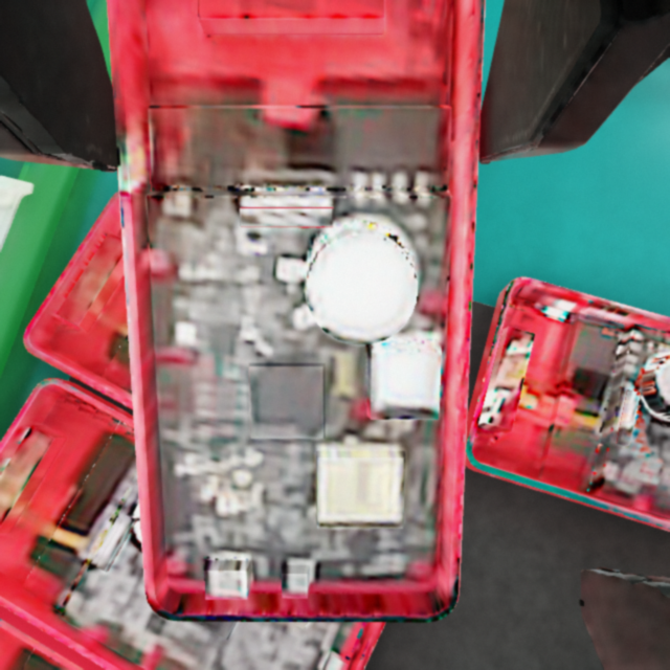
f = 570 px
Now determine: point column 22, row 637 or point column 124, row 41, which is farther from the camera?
Probably point column 22, row 637.

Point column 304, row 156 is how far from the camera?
The camera is 108 millimeters from point column 304, row 156.

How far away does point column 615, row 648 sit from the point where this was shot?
Roughly 65 millimeters from the viewpoint.

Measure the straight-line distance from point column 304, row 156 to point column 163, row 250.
roughly 32 millimeters

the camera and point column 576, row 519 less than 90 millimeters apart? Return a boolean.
false

